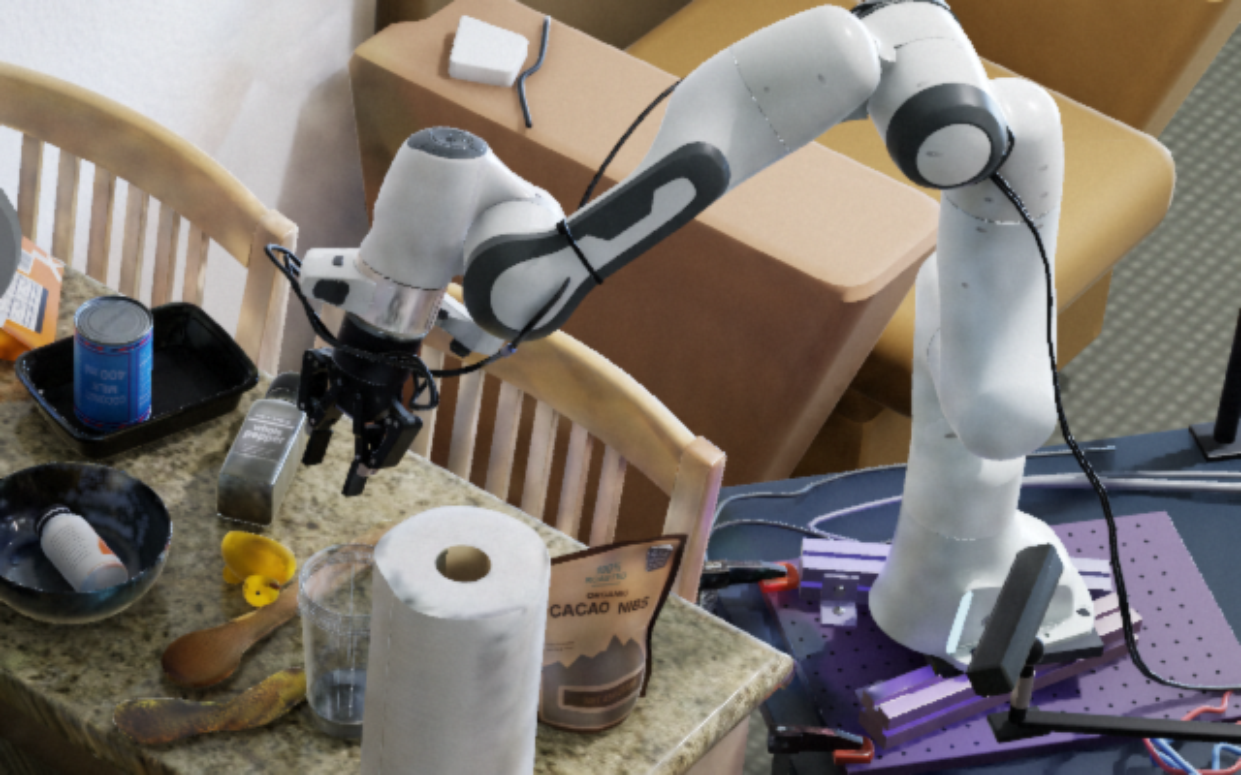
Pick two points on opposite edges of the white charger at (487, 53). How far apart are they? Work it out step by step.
Real size ≈ 8.5 cm
Edge pixels: (453, 45), (523, 62)
Size in the image = √((523 − 453)² + (62 − 45)²) = 72 px
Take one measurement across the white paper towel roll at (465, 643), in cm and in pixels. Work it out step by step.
Real size ≈ 14.7 cm
Edge pixels: (370, 637), (542, 649)
Size in the image = √((542 − 370)² + (649 − 637)²) = 172 px
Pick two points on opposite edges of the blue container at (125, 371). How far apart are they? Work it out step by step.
Real size ≈ 7.3 cm
Edge pixels: (73, 364), (150, 364)
Size in the image = 150 − 73 = 77 px
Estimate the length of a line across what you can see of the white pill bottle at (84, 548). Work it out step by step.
Real size ≈ 4.9 cm
Edge pixels: (58, 571), (99, 536)
Size in the image = √((99 − 58)² + (571 − 536)²) = 54 px
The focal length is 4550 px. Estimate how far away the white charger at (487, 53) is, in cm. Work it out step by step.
Depth = focal length × real size / size in the image = 4550 × 8.5 / 72 = 537.2 cm
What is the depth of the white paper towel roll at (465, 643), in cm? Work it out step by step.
Depth = focal length × real size / size in the image = 4550 × 14.7 / 172 = 388.9 cm
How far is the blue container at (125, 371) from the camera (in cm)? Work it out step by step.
Depth = focal length × real size / size in the image = 4550 × 7.3 / 77 = 431.4 cm
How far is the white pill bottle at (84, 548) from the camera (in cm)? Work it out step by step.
Depth = focal length × real size / size in the image = 4550 × 4.9 / 54 = 412.9 cm
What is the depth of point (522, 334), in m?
3.993
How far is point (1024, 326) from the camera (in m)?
4.192
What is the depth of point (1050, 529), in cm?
450.9
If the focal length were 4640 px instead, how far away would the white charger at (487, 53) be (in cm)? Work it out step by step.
Depth = focal length × real size / size in the image = 4640 × 8.5 / 72 = 547.8 cm
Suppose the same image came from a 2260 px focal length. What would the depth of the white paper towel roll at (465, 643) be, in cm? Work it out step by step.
Depth = focal length × real size / size in the image = 2260 × 14.7 / 172 = 193.2 cm
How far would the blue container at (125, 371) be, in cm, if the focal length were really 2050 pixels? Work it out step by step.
Depth = focal length × real size / size in the image = 2050 × 7.3 / 77 = 194.4 cm
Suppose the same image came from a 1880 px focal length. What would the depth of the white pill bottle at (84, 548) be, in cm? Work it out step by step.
Depth = focal length × real size / size in the image = 1880 × 4.9 / 54 = 170.6 cm
